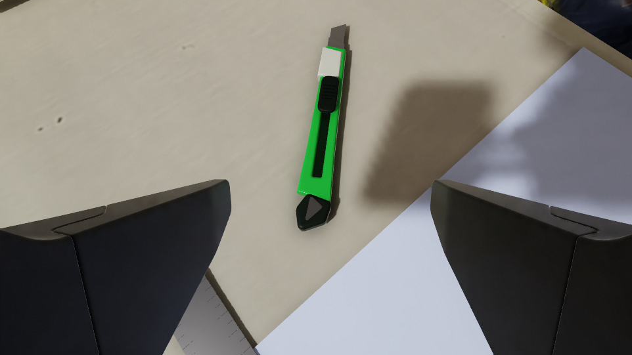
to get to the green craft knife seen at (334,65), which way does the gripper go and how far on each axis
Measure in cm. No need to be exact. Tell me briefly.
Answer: Roughly 0 centimetres right, 4 centimetres up and 14 centimetres forward.
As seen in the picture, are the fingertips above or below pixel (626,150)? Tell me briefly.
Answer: In the picture, the fingertips are below pixel (626,150).
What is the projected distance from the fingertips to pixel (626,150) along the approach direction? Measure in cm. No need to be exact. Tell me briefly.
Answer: Estimated 10 centimetres.
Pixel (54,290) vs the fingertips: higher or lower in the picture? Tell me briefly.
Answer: Pixel (54,290) is lower in the picture.
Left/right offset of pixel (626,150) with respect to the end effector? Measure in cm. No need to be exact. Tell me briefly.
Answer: 18 centimetres right, approximately.
